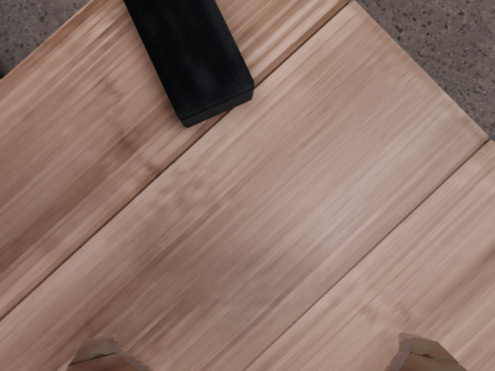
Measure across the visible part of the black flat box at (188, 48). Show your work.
Physical size ≈ 6.0 cm
Opposite edges: (153, 65), (229, 30)
Apparent size = √((229 − 153)² + (65 − 30)²) = 84 px
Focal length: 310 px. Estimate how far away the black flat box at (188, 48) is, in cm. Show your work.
Distance = focal length × physical size ÷ apparent size = 310 × 6.0 ÷ 84 = 22.1 cm
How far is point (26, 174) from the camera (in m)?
0.246
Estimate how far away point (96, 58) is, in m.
0.249
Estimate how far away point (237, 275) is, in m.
0.244
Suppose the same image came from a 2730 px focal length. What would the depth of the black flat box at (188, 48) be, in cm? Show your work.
Distance = focal length × physical size ÷ apparent size = 2730 × 6.0 ÷ 84 = 195.0 cm
